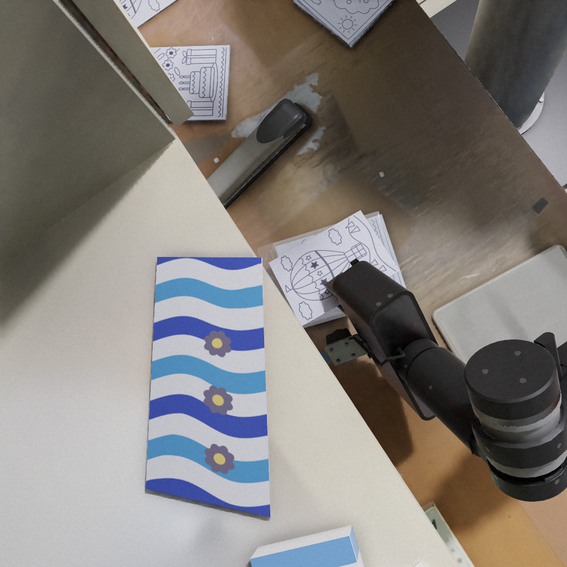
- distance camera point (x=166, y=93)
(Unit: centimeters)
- I'd estimate 35.2 cm.
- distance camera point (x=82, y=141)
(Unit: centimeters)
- I'd estimate 32.2 cm.
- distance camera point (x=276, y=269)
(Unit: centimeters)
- I'd estimate 75.3 cm.
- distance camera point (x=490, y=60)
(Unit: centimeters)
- I'd estimate 122.5 cm.
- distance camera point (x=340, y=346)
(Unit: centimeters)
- I'd estimate 63.6 cm.
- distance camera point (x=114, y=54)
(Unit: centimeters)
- I'd estimate 31.1 cm.
